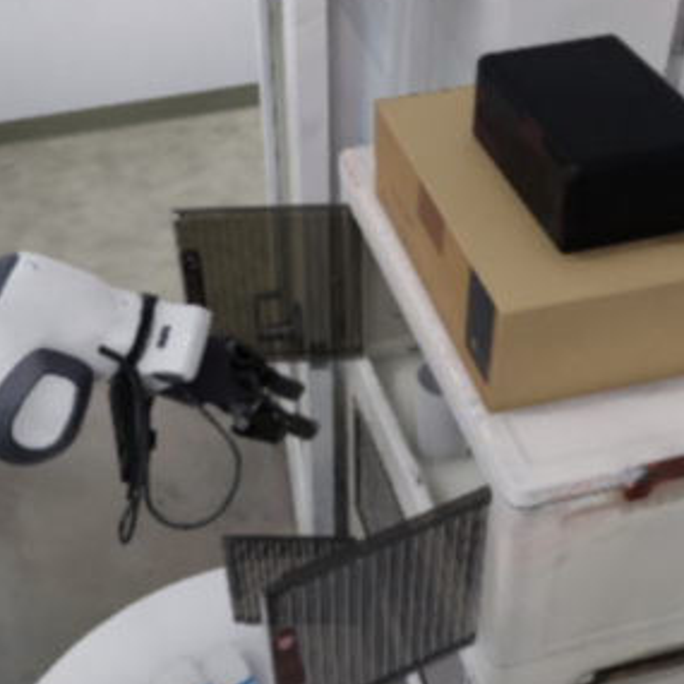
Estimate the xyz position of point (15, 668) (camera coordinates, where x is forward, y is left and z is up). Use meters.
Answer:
(2.341, 0.754, -0.755)

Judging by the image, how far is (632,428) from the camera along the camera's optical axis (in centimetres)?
75.0

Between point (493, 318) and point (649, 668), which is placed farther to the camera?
point (649, 668)

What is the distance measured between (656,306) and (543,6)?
662 millimetres

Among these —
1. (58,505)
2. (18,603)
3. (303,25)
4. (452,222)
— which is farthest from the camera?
(58,505)

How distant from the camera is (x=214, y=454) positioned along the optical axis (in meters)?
2.839

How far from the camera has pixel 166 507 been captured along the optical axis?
106.24 inches

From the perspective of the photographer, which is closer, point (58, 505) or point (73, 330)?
point (73, 330)

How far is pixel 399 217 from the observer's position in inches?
35.83

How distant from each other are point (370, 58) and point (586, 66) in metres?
1.296

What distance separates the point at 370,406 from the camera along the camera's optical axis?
1135 mm

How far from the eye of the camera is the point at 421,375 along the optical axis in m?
1.071

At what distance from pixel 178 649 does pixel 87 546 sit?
44.83 inches

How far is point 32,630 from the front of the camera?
2.418m

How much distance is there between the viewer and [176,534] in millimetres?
2632

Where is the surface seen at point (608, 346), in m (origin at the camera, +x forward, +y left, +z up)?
(0.745, -0.190, -0.004)

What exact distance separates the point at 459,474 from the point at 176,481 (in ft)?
5.879
